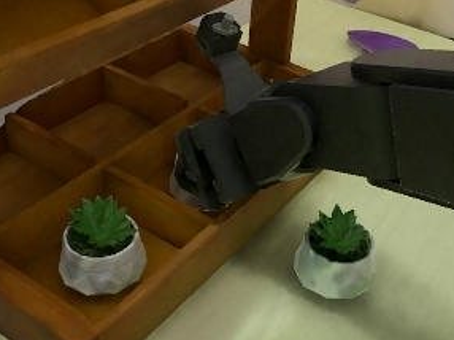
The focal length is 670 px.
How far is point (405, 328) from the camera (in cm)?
51.1
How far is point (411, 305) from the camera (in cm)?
53.1
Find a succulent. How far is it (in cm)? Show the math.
Position in the image: (110, 261)
Edge pixels: (103, 201), (103, 293)
Size in pixels = 293 - 201 = 92 px
True size ≈ 6.7 cm
Depth = focal length · true size / size in pixels = 670 · 6.7 / 92 = 48.8 cm
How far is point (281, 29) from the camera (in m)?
0.73
